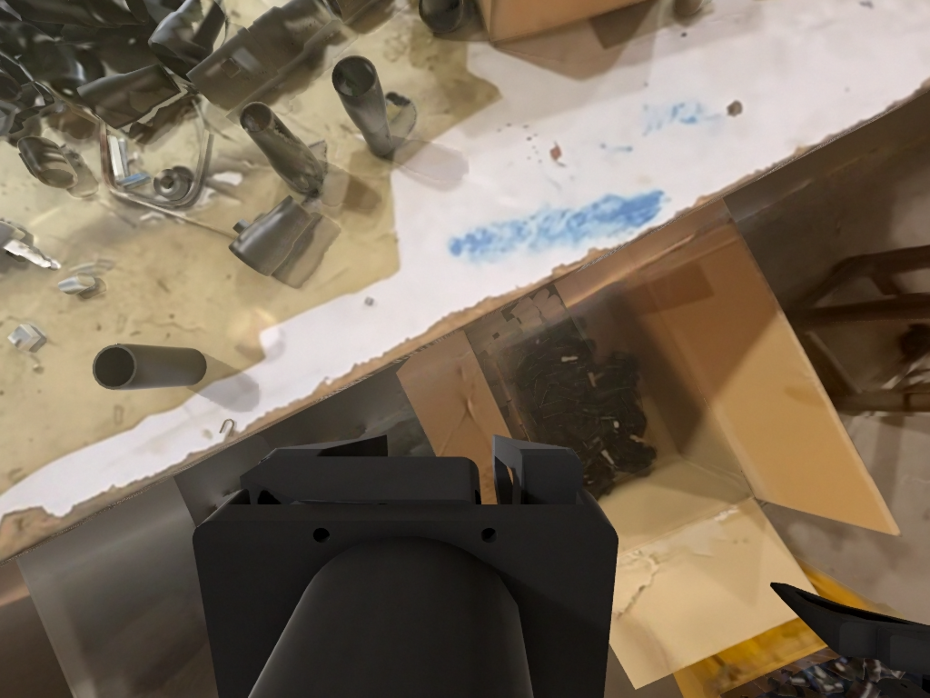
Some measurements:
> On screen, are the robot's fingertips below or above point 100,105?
Below.
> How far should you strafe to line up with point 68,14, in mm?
210 mm to the left.
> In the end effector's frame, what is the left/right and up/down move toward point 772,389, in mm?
386 mm to the right; 30 mm down.
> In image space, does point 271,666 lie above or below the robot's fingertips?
Below.
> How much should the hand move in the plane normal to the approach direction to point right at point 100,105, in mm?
201 mm to the left; 194 mm up.
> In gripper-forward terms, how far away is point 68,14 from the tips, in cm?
About 4.2 cm.
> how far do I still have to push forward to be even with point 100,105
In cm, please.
About 4.2 cm.
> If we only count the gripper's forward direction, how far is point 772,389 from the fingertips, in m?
About 0.203 m.
